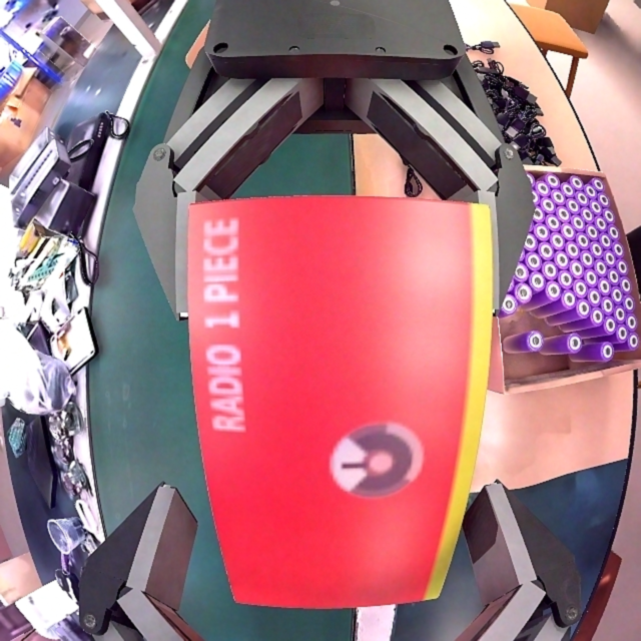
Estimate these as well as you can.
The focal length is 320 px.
Prompt: How big is the sideways gap from the hand to pixel x=156, y=317, and which way (cm)?
Response: Around 22.0 cm left.

Prompt: For alignment with pixel x=336, y=247, how much vertical motion in the tool frame does the gripper need (cm)?
Response: 7.9 cm up in the tool frame.

Prompt: How far is pixel x=156, y=317 in front of your fingers, counting only the direction they point (cm)?
Response: About 27.3 cm.

Prompt: the move, not forward, that aims the claw at pixel x=448, y=247 (cm)?
Response: 3.0 cm right and 8.0 cm up in the end effector's frame.

Prompt: Estimate the distance between the camera and pixel x=336, y=247. (in cm)
Response: It's 7.9 cm away.

